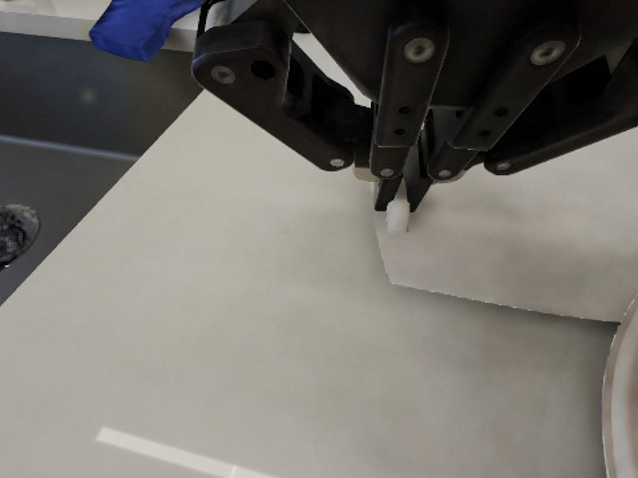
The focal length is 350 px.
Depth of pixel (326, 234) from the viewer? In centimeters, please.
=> 16.1
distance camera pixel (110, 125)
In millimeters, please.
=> 435
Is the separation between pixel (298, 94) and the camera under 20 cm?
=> Yep
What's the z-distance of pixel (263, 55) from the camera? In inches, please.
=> 3.1
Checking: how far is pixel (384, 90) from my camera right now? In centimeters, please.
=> 8.2
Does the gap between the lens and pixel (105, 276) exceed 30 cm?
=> Nope
